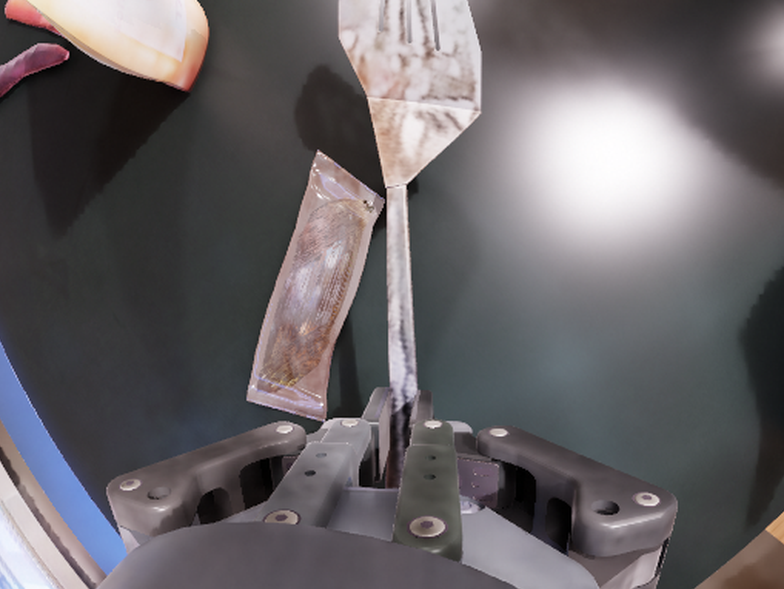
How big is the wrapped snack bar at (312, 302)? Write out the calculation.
Real size: about 12.5 cm
Edge pixels: (283, 410), (348, 172)
Size in the image = sqrt((348 - 283)^2 + (410 - 172)^2) = 247 px
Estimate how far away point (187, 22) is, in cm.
17.7
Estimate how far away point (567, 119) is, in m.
0.22
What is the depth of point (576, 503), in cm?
8.7
